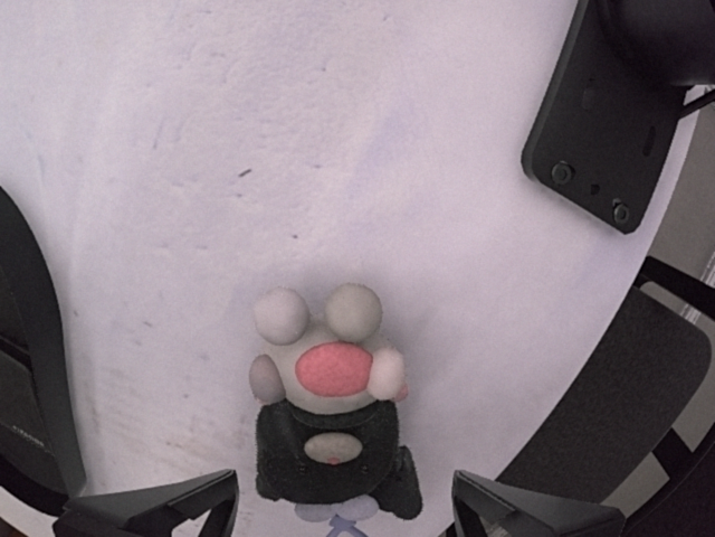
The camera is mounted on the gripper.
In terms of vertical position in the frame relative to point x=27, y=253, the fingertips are further down.
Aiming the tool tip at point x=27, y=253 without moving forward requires 16.2 cm to the left and 9.8 cm up.
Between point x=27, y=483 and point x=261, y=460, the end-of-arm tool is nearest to point x=261, y=460.
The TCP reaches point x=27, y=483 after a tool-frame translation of 31.4 cm to the left, 11.9 cm down and 7.7 cm forward.
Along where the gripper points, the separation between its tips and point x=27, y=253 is 0.6 cm.
